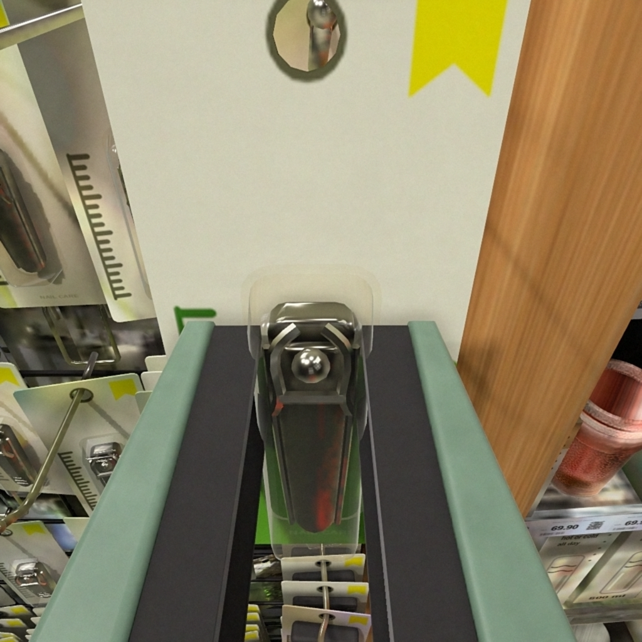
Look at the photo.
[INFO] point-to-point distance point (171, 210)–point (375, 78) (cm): 3
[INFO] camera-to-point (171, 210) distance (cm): 7
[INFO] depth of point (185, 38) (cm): 6
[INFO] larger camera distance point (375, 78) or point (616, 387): point (616, 387)
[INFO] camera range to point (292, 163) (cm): 7
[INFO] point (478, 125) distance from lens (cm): 7
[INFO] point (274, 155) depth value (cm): 7
